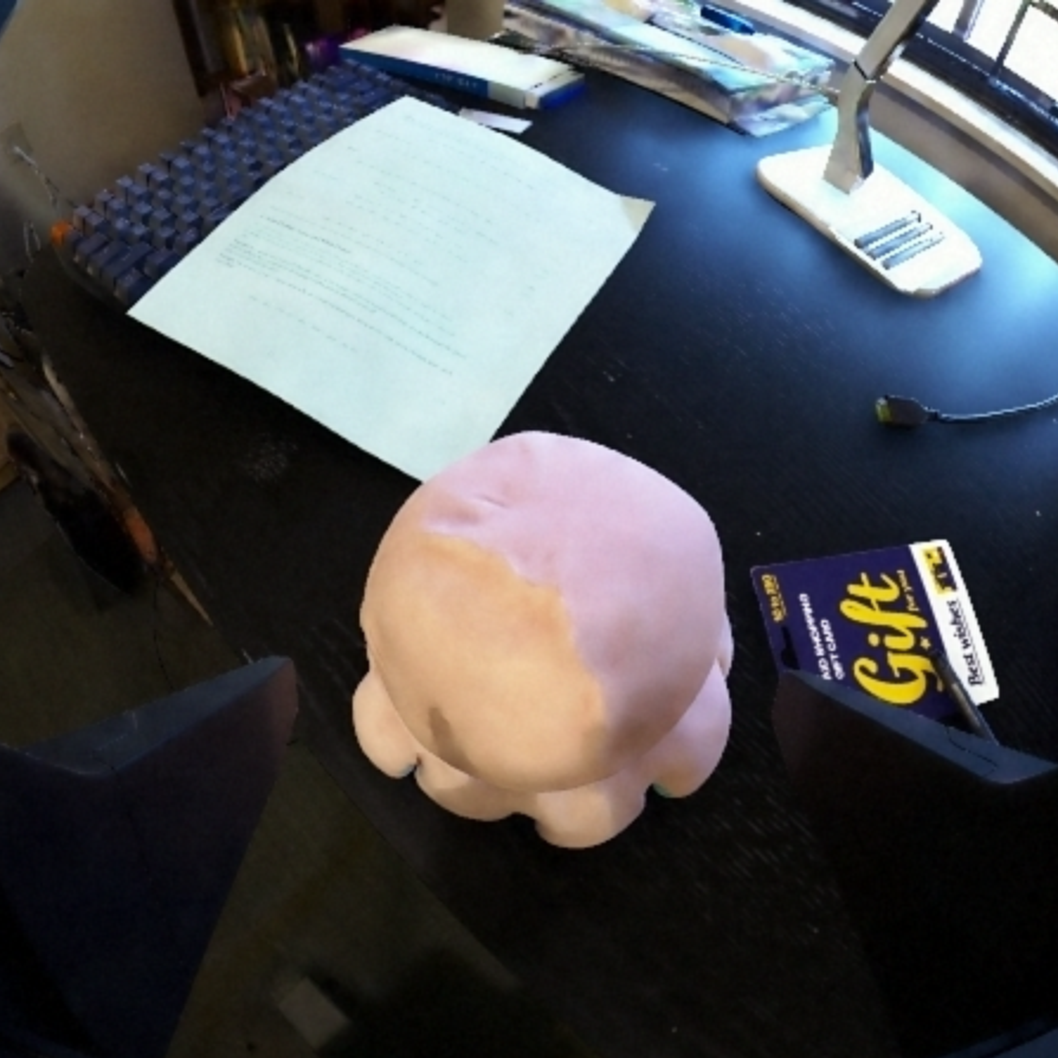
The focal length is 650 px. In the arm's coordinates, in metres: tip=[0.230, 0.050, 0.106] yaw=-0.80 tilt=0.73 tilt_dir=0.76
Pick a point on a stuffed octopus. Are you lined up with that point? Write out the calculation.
Stuffed octopus: at (559, 656)
Going straight down, the gripper lands at: (523, 743)
Offset right in the picture ≈ 0.008 m
Offset up in the picture ≈ 0.018 m
Picture right, in the arm's axes = (cos(yaw), sin(yaw)) = (cos(-0.80), sin(-0.80)) = (0.697, -0.717)
Picture up, in the arm's axes = (-sin(yaw), cos(yaw)) = (0.717, 0.697)
Move = offset right × picture right + offset up × picture up = 0.008 × (0.697, -0.717) + 0.018 × (0.717, 0.697) = (0.018, 0.007) m
Goal = tip + move = (0.230, 0.050) + (0.018, 0.007) = (0.248, 0.057) m
Length of the move = √(0.018² + 0.007²) = 0.019 m
Lined up (within 0.02 m)? 0.019 < 0.02, so yes
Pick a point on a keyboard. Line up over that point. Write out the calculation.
Keyboard: at (164, 192)
Going straight down, the gripper lands at: (523, 743)
Offset right in the picture ≈ -0.241 m
Offset up in the picture ≈ 0.351 m
Picture right, in the arm's axes = (cos(yaw), sin(yaw)) = (cos(-0.80), sin(-0.80)) = (0.697, -0.717)
Picture up, in the arm's axes = (-sin(yaw), cos(yaw)) = (0.717, 0.697)
Move = offset right × picture right + offset up × picture up = -0.241 × (0.697, -0.717) + 0.351 × (0.717, 0.697) = (0.084, 0.417) m
Goal = tip + move = (0.230, 0.050) + (0.084, 0.417) = (0.314, 0.467) m
Length of the move = √(0.084² + 0.417²) = 0.425 m
Already lined up (within 0.02 m)? 0.425 ≥ 0.02, so no
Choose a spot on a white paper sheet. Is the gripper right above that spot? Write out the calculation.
White paper sheet: at (408, 247)
Going straight down, the gripper lands at: (523, 743)
Offset right in the picture ≈ -0.064 m
Offset up in the picture ≈ 0.295 m
Picture right, in the arm's axes = (cos(yaw), sin(yaw)) = (cos(-0.80), sin(-0.80)) = (0.697, -0.717)
Picture up, in the arm's axes = (-sin(yaw), cos(yaw)) = (0.717, 0.697)
Move = offset right × picture right + offset up × picture up = -0.064 × (0.697, -0.717) + 0.295 × (0.717, 0.697) = (0.167, 0.252) m
Goal = tip + move = (0.230, 0.050) + (0.167, 0.252) = (0.397, 0.302) m
Length of the move = √(0.167² + 0.252²) = 0.302 m
Lined up (within 0.02 m)? 0.302 ≥ 0.02, so no
